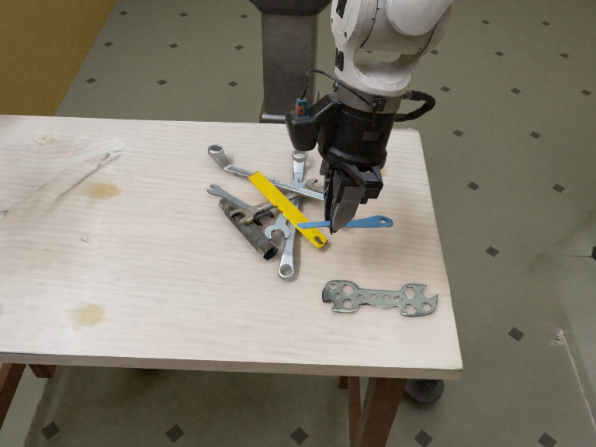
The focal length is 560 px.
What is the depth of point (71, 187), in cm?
83.4
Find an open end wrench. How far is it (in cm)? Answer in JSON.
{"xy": [278, 225], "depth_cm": 76.4}
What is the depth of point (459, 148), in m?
2.063
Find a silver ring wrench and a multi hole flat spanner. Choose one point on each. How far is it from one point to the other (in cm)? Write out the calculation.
Silver ring wrench: at (219, 157), depth ≈ 85.5 cm
Multi hole flat spanner: at (355, 303), depth ≈ 69.7 cm
Gap in the image plane ≈ 27.6 cm
Depth gap = 85.5 - 69.7 = 15.8 cm
Distance = √(gap in the image plane² + depth gap²) = √(27.6² + 15.8²) = 31.8 cm
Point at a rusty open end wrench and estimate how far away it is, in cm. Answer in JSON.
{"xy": [253, 210], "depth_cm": 77.1}
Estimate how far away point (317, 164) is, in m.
0.879
